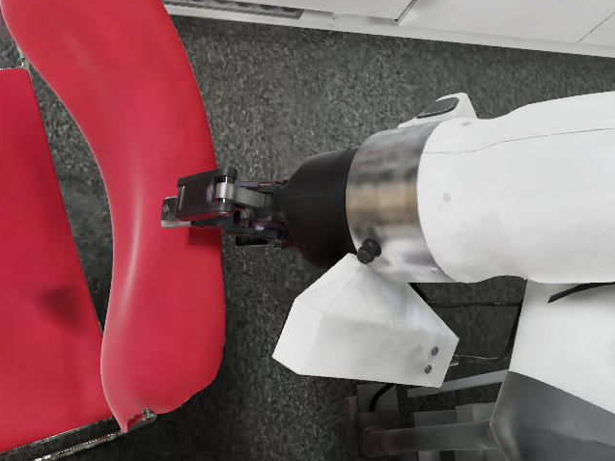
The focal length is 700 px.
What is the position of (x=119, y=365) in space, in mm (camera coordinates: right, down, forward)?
(-154, 110, 568)

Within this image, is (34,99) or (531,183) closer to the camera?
(531,183)

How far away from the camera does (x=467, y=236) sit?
0.335 metres

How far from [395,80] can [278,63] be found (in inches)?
10.71

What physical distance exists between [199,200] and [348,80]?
1.148 m

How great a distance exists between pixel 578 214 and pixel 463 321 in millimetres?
1173

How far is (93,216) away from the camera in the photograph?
49.25 inches

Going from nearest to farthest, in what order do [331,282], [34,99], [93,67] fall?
[331,282]
[93,67]
[34,99]

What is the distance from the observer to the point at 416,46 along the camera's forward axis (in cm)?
161.0

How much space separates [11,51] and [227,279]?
0.591 meters

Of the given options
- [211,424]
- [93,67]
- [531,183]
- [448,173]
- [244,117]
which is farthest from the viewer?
[244,117]

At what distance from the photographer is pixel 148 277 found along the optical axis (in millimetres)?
541

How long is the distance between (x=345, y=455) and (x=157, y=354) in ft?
2.748

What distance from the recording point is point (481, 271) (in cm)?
35.1

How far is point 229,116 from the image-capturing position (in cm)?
140.1

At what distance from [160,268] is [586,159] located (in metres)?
0.336

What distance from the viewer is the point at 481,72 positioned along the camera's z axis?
1.649m

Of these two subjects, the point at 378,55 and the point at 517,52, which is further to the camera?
the point at 517,52

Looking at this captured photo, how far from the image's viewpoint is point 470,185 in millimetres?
328

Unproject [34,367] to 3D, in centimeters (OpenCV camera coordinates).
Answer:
(-29.5, 14.9, 74.9)

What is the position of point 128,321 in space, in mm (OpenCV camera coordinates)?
(-144, 73, 559)

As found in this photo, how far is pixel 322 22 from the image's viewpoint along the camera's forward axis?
151.5 cm

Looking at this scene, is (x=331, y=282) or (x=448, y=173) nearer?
(x=448, y=173)
